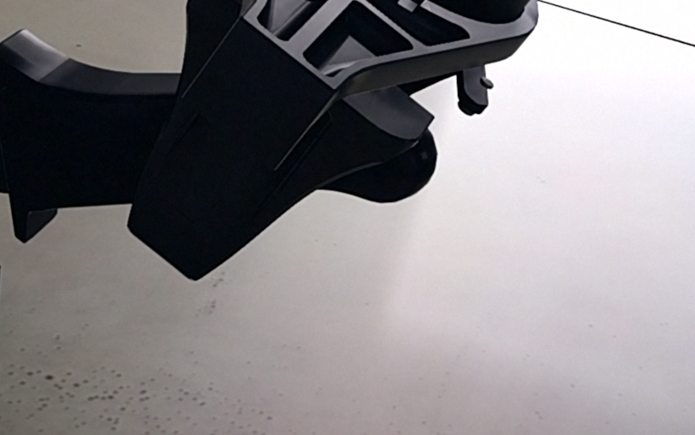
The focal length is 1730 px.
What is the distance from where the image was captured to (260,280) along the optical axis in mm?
499

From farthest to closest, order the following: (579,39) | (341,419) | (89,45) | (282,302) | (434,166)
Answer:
(579,39), (89,45), (282,302), (341,419), (434,166)

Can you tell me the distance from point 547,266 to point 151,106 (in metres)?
0.192

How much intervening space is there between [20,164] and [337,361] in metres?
0.115

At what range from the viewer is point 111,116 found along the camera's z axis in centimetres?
38.3

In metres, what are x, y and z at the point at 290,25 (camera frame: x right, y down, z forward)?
(-0.010, -0.034, 0.302)

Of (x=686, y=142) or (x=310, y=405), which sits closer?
(x=310, y=405)

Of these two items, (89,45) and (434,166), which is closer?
(434,166)

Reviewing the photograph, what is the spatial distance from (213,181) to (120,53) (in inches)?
10.11

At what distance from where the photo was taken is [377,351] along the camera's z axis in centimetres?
47.6

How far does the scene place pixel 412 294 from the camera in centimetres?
50.7

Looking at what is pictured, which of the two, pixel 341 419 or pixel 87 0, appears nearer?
pixel 341 419

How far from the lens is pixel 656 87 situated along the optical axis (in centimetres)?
68.1

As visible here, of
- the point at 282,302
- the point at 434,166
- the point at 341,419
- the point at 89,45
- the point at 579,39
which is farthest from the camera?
the point at 579,39

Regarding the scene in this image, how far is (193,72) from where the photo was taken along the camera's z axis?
1.157 feet

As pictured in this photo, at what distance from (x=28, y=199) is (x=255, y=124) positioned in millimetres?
123

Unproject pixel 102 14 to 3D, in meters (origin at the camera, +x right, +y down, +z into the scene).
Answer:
(-0.092, -0.076, 0.649)

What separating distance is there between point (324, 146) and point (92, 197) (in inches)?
2.76

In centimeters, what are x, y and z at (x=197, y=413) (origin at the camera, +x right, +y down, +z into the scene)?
(-3.8, 4.9, 43.7)

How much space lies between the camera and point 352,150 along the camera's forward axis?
345 mm

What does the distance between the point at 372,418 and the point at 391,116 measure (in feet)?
0.412

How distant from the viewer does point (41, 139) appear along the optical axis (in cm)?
39.1

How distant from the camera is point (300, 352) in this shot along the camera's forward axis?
0.469 metres
